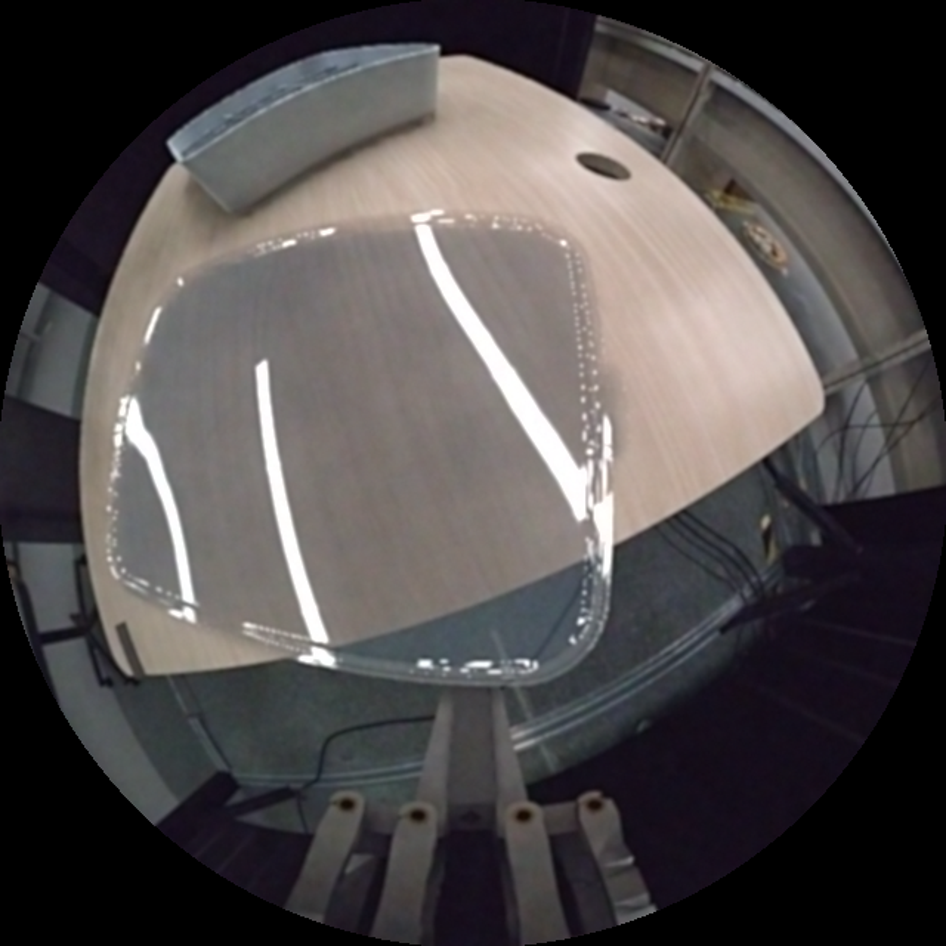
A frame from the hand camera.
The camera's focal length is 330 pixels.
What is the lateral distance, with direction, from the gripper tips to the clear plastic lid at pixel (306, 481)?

Just about 7.0 cm to the left.

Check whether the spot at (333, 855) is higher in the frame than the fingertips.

No.

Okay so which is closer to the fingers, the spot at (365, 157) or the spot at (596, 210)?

The closer one is the spot at (596, 210).

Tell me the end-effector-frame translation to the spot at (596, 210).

The fingertips will meet the spot at (596, 210) after a gripper-frame move of 8.2 cm to the right, 26.9 cm up and 5.0 cm forward.

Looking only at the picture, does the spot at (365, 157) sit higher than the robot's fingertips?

Yes.

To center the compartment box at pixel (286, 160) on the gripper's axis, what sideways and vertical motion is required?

Approximately 14.3 cm to the left and 33.7 cm up.

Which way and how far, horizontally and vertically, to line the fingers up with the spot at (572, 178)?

Move the gripper 7.4 cm to the right and 31.1 cm up.

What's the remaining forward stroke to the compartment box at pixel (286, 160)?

About 3.4 cm, forward only.

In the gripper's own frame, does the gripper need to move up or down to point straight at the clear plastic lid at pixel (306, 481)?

In the gripper's frame, pointing straight at the clear plastic lid at pixel (306, 481) requires the gripper to move up.

